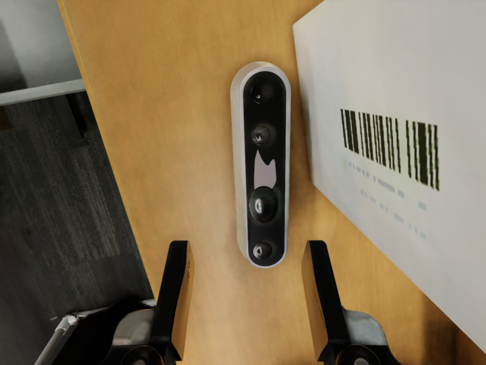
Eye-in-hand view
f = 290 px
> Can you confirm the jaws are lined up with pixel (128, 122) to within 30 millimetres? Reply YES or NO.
NO
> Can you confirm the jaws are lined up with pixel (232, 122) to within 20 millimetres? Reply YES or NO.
NO
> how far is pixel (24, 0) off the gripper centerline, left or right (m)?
left by 0.237 metres
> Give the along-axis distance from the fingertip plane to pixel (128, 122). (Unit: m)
0.043 metres
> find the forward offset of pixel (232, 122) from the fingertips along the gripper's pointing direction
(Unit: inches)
1.3 inches
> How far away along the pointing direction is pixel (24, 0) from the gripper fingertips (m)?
0.294 metres
